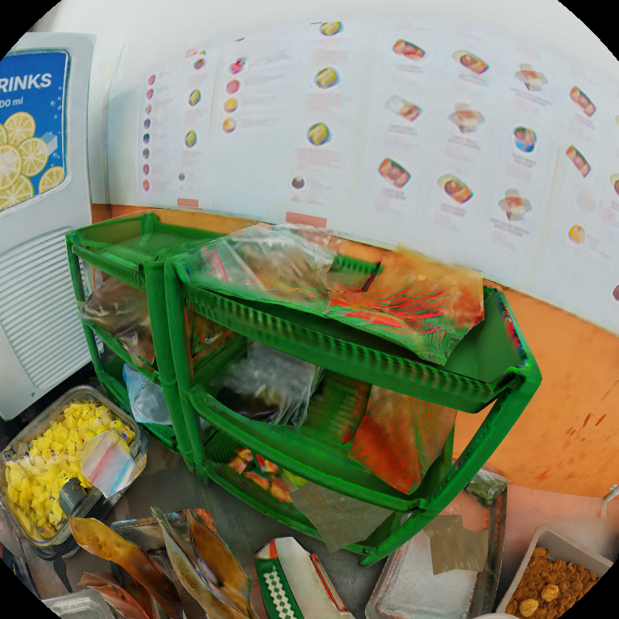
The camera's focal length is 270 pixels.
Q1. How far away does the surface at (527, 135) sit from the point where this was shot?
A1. 0.17 metres or so.

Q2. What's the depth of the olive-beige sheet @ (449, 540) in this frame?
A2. I'd estimate 0.27 metres.

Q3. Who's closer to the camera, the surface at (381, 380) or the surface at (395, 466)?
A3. That would be the surface at (381, 380).

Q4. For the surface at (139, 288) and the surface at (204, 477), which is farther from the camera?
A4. It's the surface at (204, 477).

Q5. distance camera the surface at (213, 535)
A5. I'd estimate 0.17 metres.

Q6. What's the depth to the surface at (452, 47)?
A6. Close to 0.16 metres.

